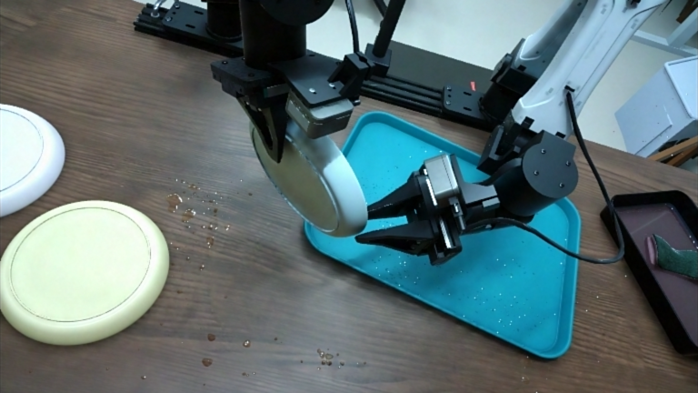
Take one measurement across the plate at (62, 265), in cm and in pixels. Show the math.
Physical size ≈ 17.3 cm
Edge pixels: (84, 201), (84, 343)
Apparent size = 343 − 201 = 142 px
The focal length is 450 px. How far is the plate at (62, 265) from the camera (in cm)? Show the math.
Distance from the camera = focal length × physical size / apparent size = 450 × 17.3 / 142 = 54.8 cm
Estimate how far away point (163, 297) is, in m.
0.544
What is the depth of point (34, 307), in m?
0.485
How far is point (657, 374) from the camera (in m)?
0.645
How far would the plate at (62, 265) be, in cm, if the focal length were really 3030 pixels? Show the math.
Distance from the camera = focal length × physical size / apparent size = 3030 × 17.3 / 142 = 369.1 cm
